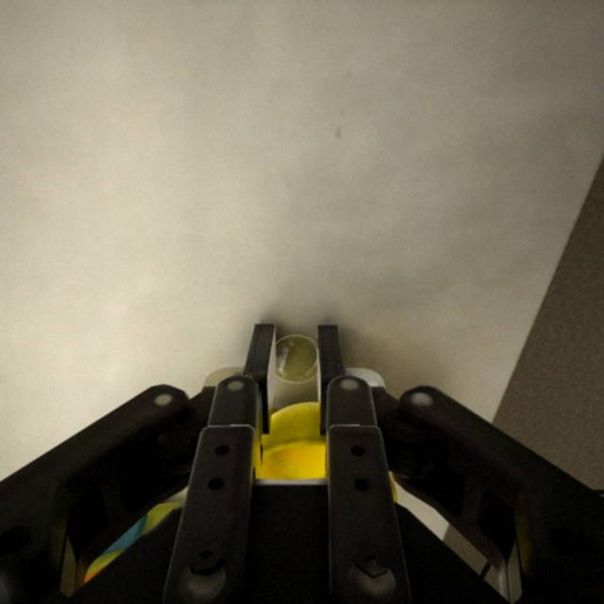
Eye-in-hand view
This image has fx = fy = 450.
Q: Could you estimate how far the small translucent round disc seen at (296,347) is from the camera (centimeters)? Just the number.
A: 16.1
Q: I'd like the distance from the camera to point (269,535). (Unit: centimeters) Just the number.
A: 8.0
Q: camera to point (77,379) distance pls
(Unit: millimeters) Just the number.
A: 175
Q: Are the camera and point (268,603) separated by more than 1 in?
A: Yes.
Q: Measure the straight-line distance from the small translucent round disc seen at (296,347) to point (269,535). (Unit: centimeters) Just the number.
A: 8.5
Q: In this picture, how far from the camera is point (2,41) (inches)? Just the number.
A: 5.1
